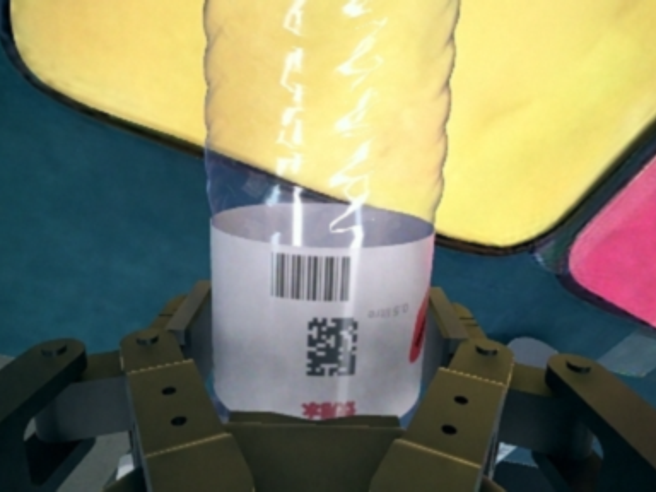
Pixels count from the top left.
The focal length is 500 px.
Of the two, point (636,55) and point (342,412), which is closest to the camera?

That would be point (342,412).

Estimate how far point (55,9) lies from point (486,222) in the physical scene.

About 9.0 inches, straight-line.

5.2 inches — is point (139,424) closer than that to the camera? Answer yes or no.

yes

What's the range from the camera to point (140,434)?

That's 2.9 inches.

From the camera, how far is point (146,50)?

Depth: 8.2 inches.

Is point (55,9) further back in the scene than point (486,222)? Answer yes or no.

no

